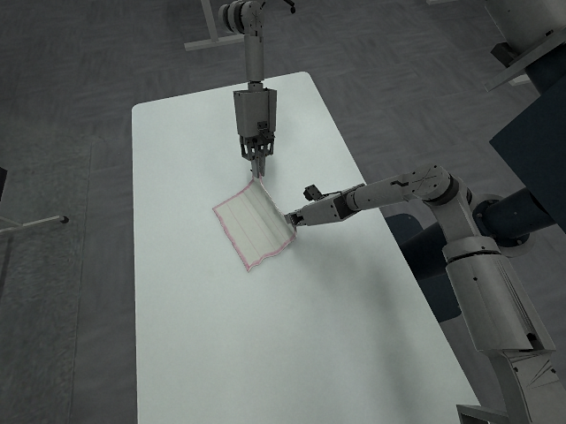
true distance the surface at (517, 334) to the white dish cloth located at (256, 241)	53.4 cm
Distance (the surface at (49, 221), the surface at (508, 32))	213.7 cm
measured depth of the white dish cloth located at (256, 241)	65.3 cm
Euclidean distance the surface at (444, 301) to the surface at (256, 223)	98.0 cm
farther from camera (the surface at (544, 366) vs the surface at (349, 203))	the surface at (349, 203)
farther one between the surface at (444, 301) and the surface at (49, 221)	the surface at (49, 221)
